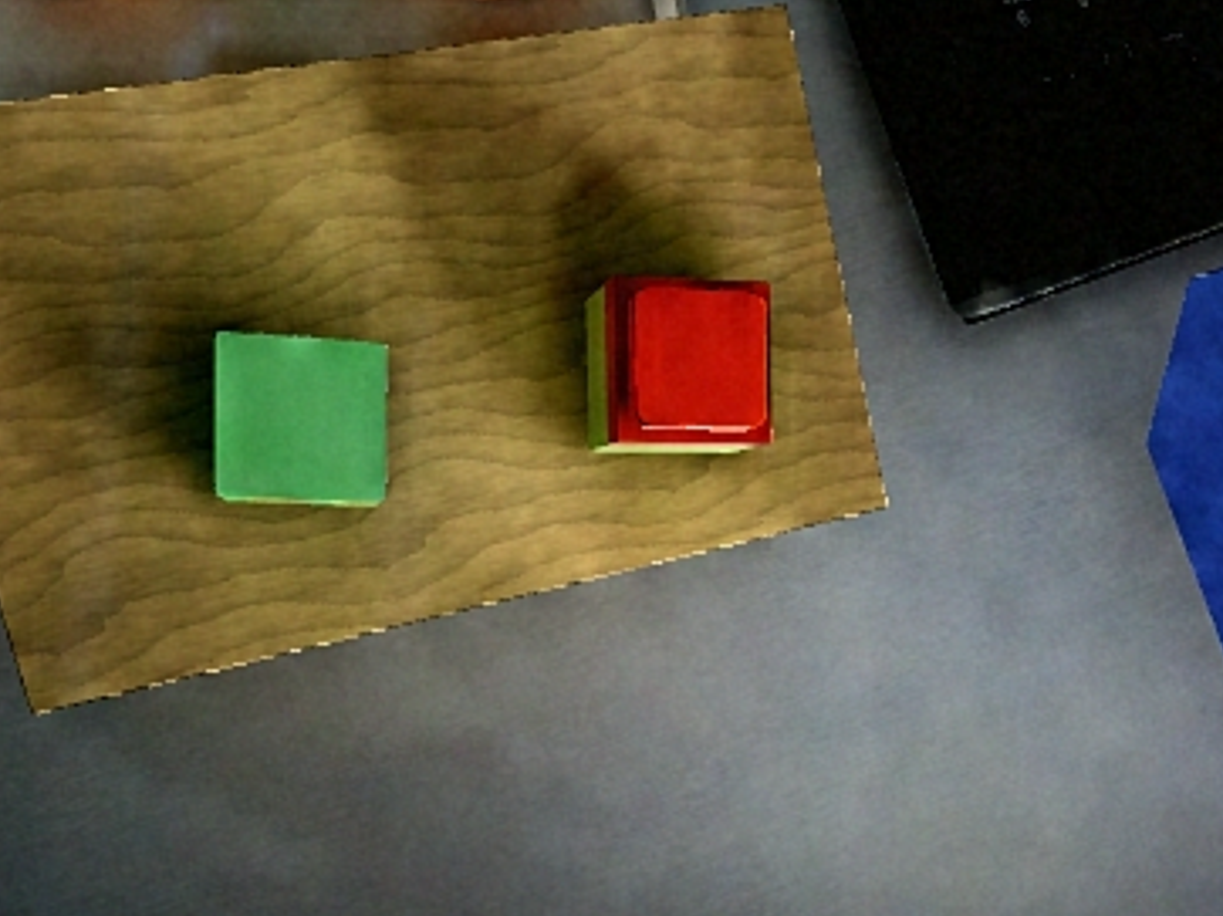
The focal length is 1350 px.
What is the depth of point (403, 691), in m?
0.350
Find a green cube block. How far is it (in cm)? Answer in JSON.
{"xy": [315, 414], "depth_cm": 24.4}
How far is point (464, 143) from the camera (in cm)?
27.7
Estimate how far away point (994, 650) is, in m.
0.401
